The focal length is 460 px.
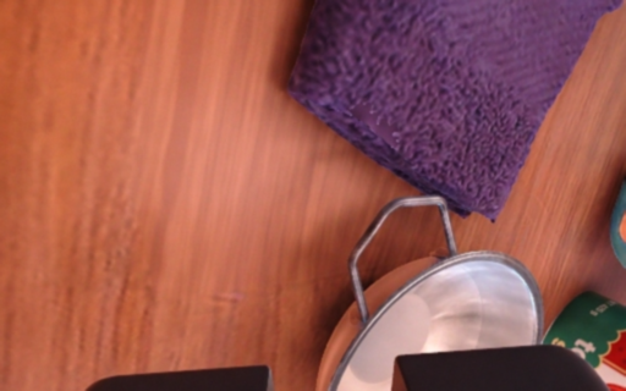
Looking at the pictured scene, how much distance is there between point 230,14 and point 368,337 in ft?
0.40

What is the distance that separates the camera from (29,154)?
0.09 m

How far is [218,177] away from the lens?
119mm

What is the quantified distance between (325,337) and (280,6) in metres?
0.11

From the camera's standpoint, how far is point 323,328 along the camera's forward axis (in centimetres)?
16.0

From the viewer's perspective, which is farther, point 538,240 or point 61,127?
point 538,240

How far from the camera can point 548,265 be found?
23.8 centimetres

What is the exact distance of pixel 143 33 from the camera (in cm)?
9.8

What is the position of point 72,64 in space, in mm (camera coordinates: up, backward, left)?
(26, -92, 48)

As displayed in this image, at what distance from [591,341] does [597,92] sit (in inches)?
5.25

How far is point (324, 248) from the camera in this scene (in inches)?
5.80

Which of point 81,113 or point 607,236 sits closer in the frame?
point 81,113

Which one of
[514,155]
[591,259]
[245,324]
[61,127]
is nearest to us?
[61,127]

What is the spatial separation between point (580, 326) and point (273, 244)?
0.21 meters

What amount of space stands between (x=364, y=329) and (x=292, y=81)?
0.228 ft

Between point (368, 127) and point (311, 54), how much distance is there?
29 mm

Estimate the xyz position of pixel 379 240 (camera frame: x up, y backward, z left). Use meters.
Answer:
(-0.015, -0.160, -0.023)

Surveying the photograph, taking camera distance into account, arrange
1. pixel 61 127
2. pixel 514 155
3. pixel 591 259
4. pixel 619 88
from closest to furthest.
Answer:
pixel 61 127, pixel 514 155, pixel 619 88, pixel 591 259

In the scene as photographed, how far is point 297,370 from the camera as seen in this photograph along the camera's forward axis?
16.0cm

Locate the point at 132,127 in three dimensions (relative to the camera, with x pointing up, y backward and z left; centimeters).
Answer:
(1.5, -10.3, 4.0)

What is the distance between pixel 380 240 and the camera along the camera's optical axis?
0.527ft

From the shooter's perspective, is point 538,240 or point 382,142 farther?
point 538,240

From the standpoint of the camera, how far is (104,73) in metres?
0.10
